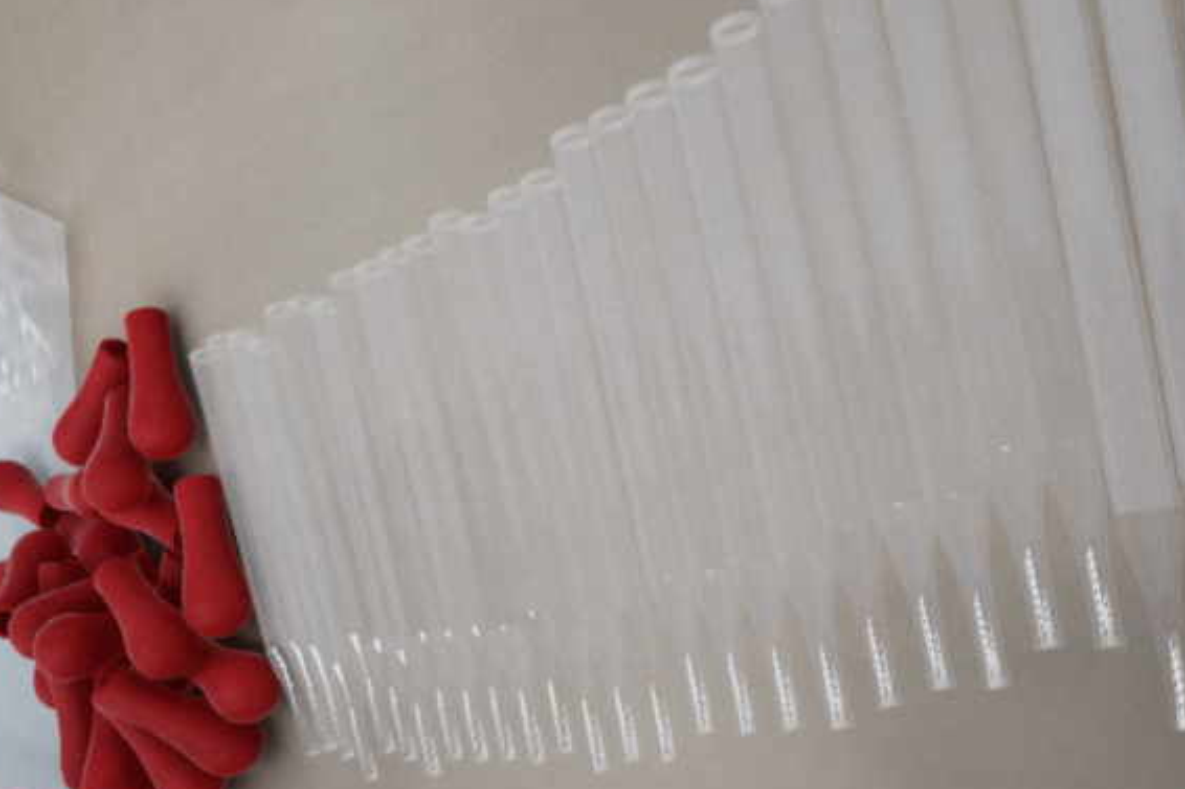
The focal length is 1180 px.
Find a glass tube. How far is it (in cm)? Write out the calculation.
Pixel: (756, 116)
Edges: (728, 14), (890, 707)
Apparent size = sqrt((890 - 728)^2 + (707 - 14)^2) = 712 px
Actual size ≈ 9.5 cm
Depth = focal length * actual size / apparent size = 1180 * 9.5 / 712 = 15.7 cm
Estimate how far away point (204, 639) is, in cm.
27.9
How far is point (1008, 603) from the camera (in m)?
0.147
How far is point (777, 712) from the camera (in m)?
0.172
